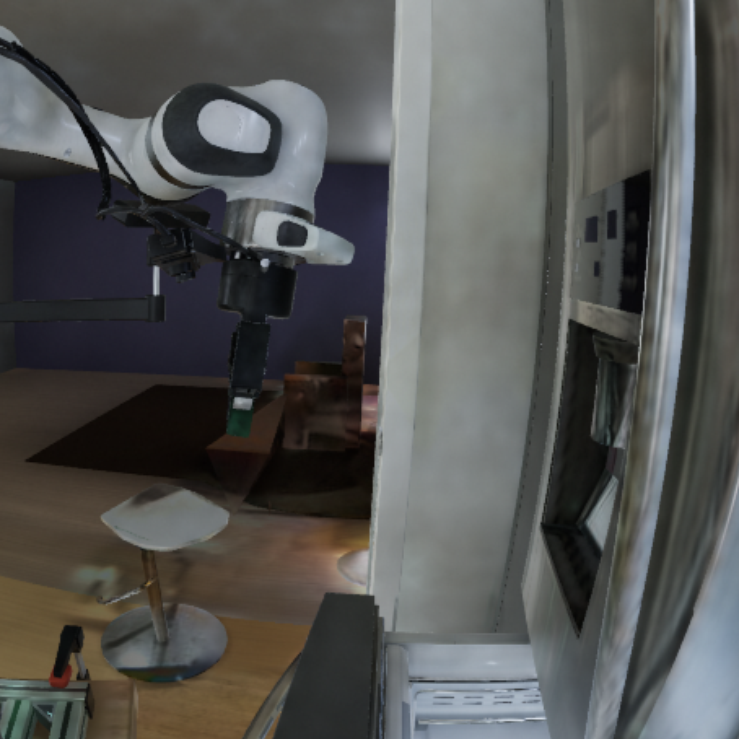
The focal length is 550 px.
the point at (720, 205) vs the white bar stool located at (191, 648), which is further away -> The white bar stool located at (191, 648)
Less than 33in from the camera: is that where the point at (176, 261) is? Yes or no? -> Yes
What's the depth to the point at (544, 59) in inches? -> 39.1in
